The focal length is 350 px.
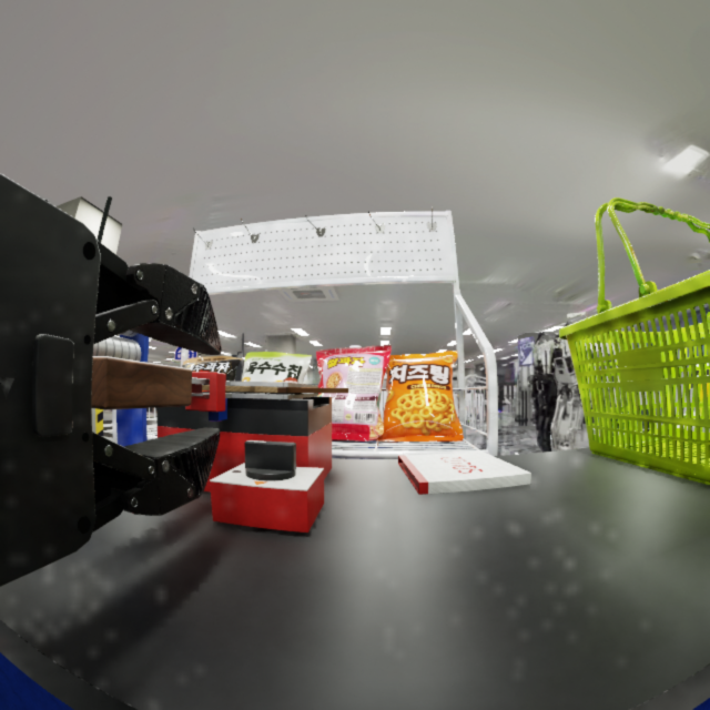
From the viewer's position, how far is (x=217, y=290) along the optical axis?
0.830 metres

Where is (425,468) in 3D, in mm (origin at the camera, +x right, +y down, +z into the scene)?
(76, 123, 360)

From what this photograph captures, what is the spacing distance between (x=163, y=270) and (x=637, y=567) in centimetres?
26.6

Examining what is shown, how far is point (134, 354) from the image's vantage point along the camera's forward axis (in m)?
0.398

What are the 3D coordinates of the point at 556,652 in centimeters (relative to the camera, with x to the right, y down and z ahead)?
(7.3, 10.7, 7.8)

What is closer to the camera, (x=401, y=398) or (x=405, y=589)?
(x=405, y=589)

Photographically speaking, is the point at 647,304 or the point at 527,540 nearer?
the point at 527,540

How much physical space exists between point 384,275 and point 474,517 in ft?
2.100

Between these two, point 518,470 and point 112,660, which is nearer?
point 112,660

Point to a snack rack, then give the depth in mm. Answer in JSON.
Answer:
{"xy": [379, 222], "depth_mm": 813}

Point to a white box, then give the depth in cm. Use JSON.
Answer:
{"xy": [418, 470], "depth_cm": 35.1}

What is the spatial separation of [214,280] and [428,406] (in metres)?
0.616

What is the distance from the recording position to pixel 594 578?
0.394 feet

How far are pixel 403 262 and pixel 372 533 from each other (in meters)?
0.678

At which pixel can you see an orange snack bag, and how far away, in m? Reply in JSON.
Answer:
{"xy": [414, 388], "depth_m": 0.676}

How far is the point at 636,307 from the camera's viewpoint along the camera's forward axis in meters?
0.275

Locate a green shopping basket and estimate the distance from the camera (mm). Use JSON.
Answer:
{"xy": [632, 368], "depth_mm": 303}

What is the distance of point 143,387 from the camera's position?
15.5 centimetres

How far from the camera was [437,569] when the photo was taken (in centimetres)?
16.0

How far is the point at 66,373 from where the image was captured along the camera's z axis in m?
0.058

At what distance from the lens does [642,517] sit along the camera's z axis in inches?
6.75
